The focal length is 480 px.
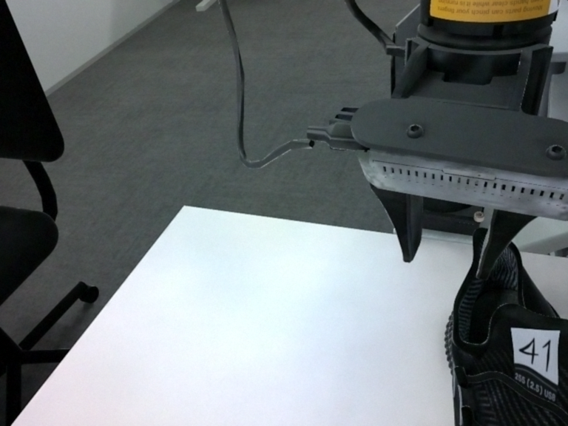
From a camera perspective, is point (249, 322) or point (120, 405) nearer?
point (120, 405)

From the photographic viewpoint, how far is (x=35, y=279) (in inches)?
66.91

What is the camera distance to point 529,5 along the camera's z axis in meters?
0.19

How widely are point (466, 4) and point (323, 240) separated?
32.2 cm

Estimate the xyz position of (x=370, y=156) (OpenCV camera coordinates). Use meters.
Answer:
(0.033, -0.021, 0.183)

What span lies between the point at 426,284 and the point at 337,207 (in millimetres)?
1256

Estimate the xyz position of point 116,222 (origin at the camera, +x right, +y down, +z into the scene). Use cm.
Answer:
(-64.4, 3.8, 186.0)

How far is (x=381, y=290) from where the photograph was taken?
0.43m

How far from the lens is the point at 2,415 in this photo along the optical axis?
130.3cm

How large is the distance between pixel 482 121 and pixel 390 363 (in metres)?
0.25

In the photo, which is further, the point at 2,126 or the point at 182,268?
the point at 2,126

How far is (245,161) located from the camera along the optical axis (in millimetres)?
243

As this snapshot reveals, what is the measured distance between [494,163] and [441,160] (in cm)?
1.8

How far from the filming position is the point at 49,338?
1480mm

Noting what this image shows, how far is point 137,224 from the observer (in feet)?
5.99

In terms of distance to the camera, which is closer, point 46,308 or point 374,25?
point 374,25

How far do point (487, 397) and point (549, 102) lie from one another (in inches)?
24.99

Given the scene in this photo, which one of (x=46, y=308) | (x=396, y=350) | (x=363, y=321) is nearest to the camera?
(x=396, y=350)

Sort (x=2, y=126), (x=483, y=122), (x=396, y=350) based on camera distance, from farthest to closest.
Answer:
1. (x=2, y=126)
2. (x=396, y=350)
3. (x=483, y=122)

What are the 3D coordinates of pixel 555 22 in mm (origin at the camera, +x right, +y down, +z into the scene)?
(348, -244, 621)

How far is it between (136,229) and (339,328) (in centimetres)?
151.8

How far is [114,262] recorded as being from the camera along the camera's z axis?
168.6 cm

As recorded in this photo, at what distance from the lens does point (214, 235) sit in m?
0.53
